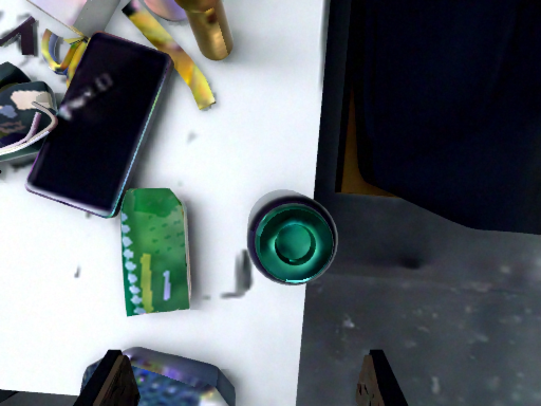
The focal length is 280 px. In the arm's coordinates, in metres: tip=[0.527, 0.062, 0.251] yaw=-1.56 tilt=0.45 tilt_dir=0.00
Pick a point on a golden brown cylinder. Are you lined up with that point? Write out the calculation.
Golden brown cylinder: at (212, 33)
Spot straight below the gripper: (261, 264)
Offset right in the picture: about -0.037 m
Offset up in the picture: about 0.195 m
Picture right, in the arm's axes = (cos(yaw), sin(yaw)) = (cos(-1.56), sin(-1.56)) = (0.011, -1.000)
Picture up, in the arm's axes = (-sin(yaw), cos(yaw)) = (1.000, 0.011)
Move = offset right * picture right + offset up * picture up = -0.037 * (0.011, -1.000) + 0.195 * (1.000, 0.011) = (0.195, 0.039) m
New position = tip + move = (0.527, 0.062) + (0.195, 0.039) = (0.722, 0.101) m
Length of the move = sqrt(0.195^2 + 0.039^2) = 0.199 m
Lined up (within 0.02 m)? 0.199 >= 0.02, so no
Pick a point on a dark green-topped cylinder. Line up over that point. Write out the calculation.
Dark green-topped cylinder: at (290, 255)
Spot straight below the gripper: (261, 264)
Offset right in the picture: about 0.020 m
Offset up in the picture: about 0.030 m
Picture right, in the arm's axes = (cos(yaw), sin(yaw)) = (cos(-1.56), sin(-1.56)) = (0.011, -1.000)
Picture up, in the arm's axes = (-sin(yaw), cos(yaw)) = (1.000, 0.011)
Move = offset right * picture right + offset up * picture up = 0.020 * (0.011, -1.000) + 0.030 * (1.000, 0.011) = (0.030, -0.020) m
New position = tip + move = (0.527, 0.062) + (0.030, -0.020) = (0.557, 0.042) m
Length of the move = sqrt(0.030^2 + (-0.020)^2) = 0.036 m
Already lined up (within 0.02 m)? 0.036 >= 0.02, so no
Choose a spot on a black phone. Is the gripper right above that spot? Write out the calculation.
Black phone: at (122, 109)
Spot straight below the gripper: (261, 264)
Offset right in the picture: about -0.121 m
Offset up in the picture: about 0.141 m
Picture right, in the arm's axes = (cos(yaw), sin(yaw)) = (cos(-1.56), sin(-1.56)) = (0.011, -1.000)
Picture up, in the arm's axes = (-sin(yaw), cos(yaw)) = (1.000, 0.011)
Move = offset right * picture right + offset up * picture up = -0.121 * (0.011, -1.000) + 0.141 * (1.000, 0.011) = (0.140, 0.123) m
New position = tip + move = (0.527, 0.062) + (0.140, 0.123) = (0.667, 0.185) m
Length of the move = sqrt(0.140^2 + 0.123^2) = 0.186 m
Lined up (within 0.02 m)? 0.186 >= 0.02, so no
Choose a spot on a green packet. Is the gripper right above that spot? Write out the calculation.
Green packet: at (167, 276)
Spot straight below the gripper: (261, 264)
Offset right in the picture: about -0.078 m
Offset up in the picture: about -0.002 m
Picture right, in the arm's axes = (cos(yaw), sin(yaw)) = (cos(-1.56), sin(-1.56)) = (0.011, -1.000)
Picture up, in the arm's axes = (-sin(yaw), cos(yaw)) = (1.000, 0.011)
Move = offset right * picture right + offset up * picture up = -0.078 * (0.011, -1.000) + (-0.002) * (1.000, 0.011) = (-0.003, 0.078) m
New position = tip + move = (0.527, 0.062) + (-0.003, 0.078) = (0.524, 0.140) m
Length of the move = sqrt((-0.003)^2 + 0.078^2) = 0.078 m
Lined up (within 0.02 m)? 0.078 >= 0.02, so no
